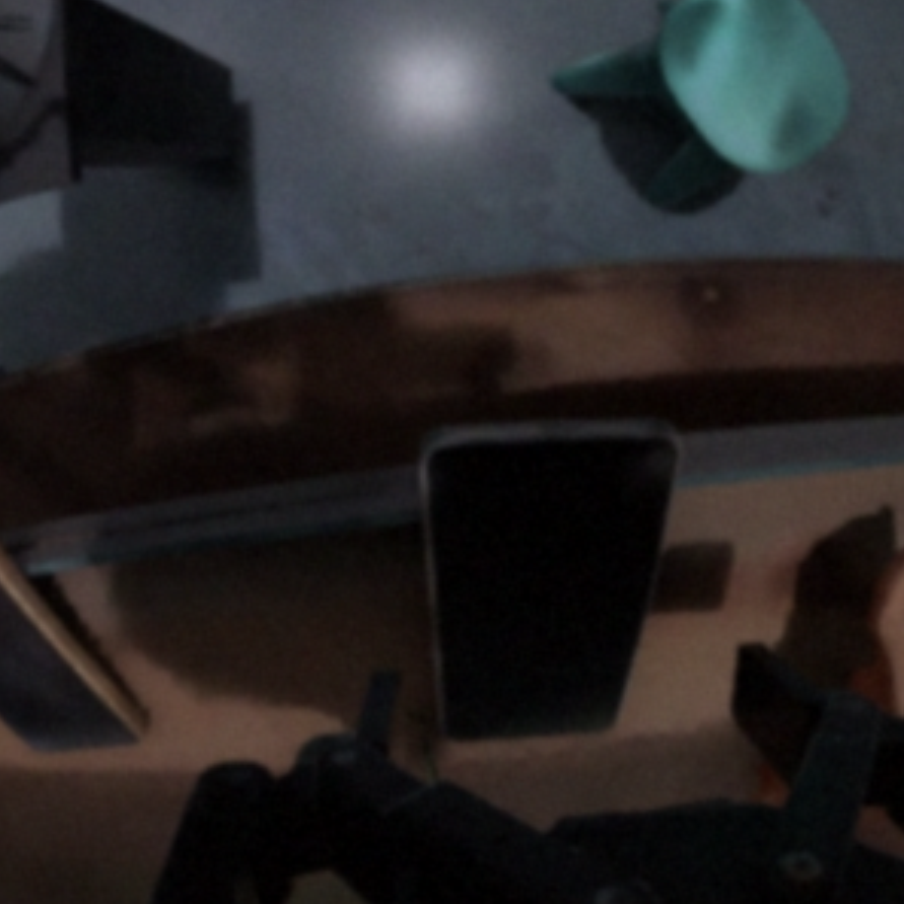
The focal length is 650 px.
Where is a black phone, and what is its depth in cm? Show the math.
Pixel: (546, 634)
Opposite edges: (429, 585), (656, 575)
Apparent size = √((656 − 429)² + (585 − 575)²) = 227 px
True size ≈ 7.3 cm
Depth = focal length × true size ÷ apparent size = 650 × 7.3 ÷ 227 = 20.9 cm
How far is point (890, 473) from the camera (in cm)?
20.1
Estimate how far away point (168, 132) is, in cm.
47.0
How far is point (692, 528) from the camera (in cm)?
21.5
